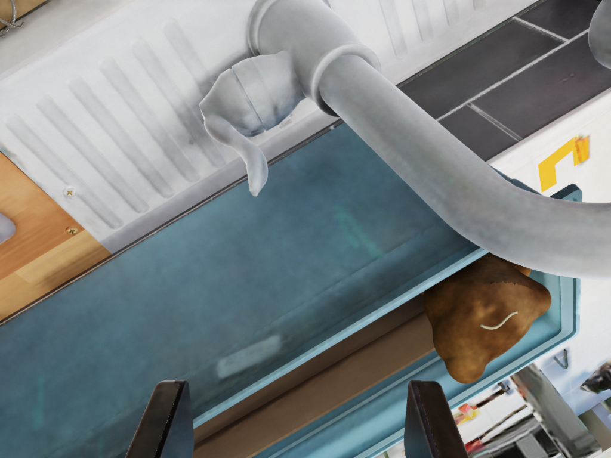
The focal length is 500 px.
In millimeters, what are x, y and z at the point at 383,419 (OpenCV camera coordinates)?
(36, 88, 232)

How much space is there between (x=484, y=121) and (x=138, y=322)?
0.198 m

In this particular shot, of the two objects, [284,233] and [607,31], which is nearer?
[607,31]

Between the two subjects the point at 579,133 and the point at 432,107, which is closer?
the point at 432,107

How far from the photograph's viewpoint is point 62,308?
0.246 m

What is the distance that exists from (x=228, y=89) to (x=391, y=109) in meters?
0.083

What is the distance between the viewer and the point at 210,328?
194 mm

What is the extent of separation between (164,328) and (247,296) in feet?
0.126

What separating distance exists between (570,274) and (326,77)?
0.123 m

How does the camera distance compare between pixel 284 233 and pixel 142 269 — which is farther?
pixel 142 269

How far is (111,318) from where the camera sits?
8.82 inches

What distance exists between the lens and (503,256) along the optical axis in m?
0.134

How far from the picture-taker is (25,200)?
27.6 cm

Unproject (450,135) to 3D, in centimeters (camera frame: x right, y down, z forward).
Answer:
(4.5, -3.0, 15.8)

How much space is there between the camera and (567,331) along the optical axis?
0.228 meters

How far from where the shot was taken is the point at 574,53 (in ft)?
0.886

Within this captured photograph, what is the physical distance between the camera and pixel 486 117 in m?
0.265

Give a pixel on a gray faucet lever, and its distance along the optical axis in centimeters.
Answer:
[245, 107], 22.1 centimeters
